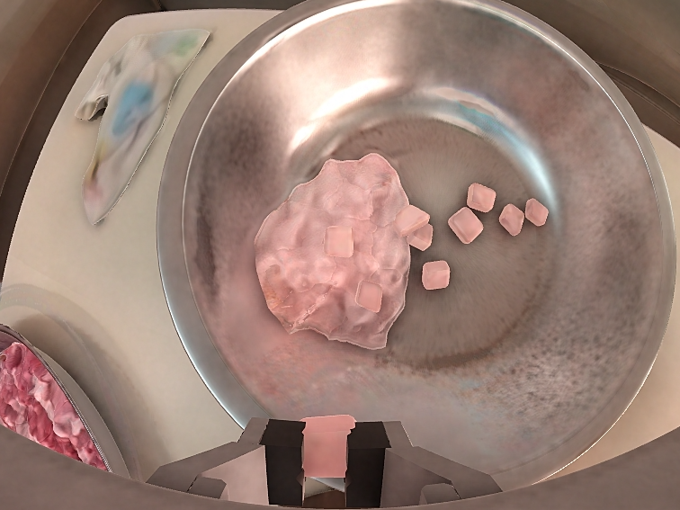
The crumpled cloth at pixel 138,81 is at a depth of 22 cm.
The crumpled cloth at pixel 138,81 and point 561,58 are 32 cm apart.
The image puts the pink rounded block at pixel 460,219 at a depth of 20 cm.
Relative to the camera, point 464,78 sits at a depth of 21 cm.
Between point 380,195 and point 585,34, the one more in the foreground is point 380,195.
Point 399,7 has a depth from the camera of 17 cm.
